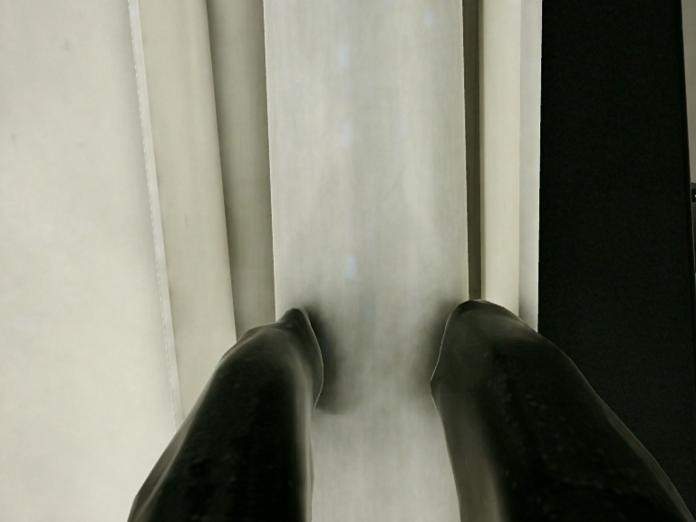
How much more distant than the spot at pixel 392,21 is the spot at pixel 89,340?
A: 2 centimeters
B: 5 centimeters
B
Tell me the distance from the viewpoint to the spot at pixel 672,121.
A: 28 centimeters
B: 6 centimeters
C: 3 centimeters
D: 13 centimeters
D
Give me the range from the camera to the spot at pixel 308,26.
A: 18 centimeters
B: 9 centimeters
B
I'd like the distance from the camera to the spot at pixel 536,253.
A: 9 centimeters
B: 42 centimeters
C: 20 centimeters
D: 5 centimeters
A
